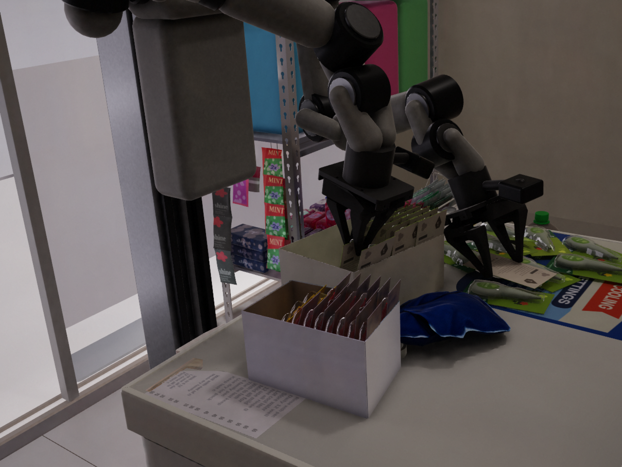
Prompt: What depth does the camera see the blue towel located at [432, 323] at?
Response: 81.9 centimetres.

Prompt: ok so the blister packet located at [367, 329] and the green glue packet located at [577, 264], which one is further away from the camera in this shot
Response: The green glue packet.

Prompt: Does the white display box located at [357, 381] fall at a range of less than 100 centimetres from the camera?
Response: Yes.

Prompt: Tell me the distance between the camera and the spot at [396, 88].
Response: 264.7 centimetres.

